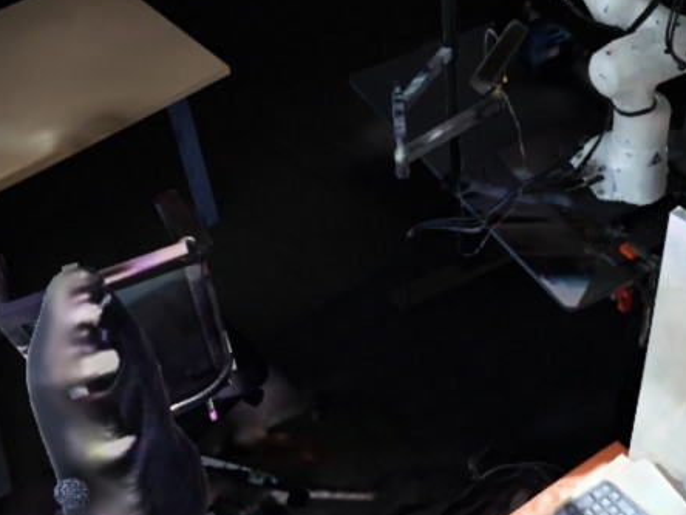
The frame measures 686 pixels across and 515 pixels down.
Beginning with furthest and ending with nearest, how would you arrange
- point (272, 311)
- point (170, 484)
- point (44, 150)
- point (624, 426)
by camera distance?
point (272, 311) → point (44, 150) → point (624, 426) → point (170, 484)

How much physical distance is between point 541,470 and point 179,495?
861 millimetres

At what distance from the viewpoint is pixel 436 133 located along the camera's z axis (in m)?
1.686

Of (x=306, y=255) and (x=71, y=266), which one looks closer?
(x=71, y=266)

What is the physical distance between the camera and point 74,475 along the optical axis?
1.783 m

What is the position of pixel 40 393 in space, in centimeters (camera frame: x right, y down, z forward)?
(-53.4, 24.0, 168.9)

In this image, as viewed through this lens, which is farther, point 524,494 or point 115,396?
point 524,494

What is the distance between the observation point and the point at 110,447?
1.732 m

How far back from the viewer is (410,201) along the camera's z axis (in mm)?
3579

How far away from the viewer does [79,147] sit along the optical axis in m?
2.767

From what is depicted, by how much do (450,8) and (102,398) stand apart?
1013 mm

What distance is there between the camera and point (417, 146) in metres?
1.667

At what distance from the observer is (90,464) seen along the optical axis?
1.754 m

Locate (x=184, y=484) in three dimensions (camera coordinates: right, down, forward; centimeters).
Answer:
(-30.7, 44.0, 185.8)

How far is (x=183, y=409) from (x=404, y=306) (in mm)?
1113

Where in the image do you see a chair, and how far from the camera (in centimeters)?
(104,364), 164.2 centimeters

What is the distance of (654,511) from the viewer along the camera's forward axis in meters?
1.557

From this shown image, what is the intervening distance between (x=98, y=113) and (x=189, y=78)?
30.0 centimetres
